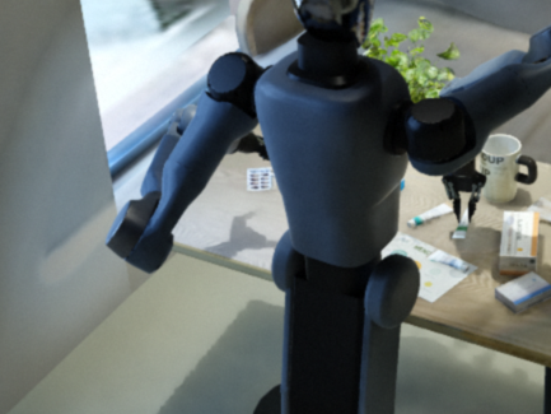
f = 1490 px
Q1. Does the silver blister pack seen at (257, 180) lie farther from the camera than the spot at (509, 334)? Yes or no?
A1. Yes

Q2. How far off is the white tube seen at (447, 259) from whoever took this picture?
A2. I'd estimate 3.14 m.

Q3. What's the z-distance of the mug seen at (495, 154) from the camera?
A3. Depth: 3.34 m.

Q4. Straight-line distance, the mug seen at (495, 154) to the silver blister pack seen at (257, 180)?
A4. ~0.55 m

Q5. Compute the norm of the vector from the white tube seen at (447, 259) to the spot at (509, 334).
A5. Best guess: 0.27 m.

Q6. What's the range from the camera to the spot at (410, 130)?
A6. 2.56 m.

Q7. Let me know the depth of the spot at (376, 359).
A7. 2.89 m, roughly.

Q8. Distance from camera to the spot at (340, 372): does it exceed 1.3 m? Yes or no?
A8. Yes

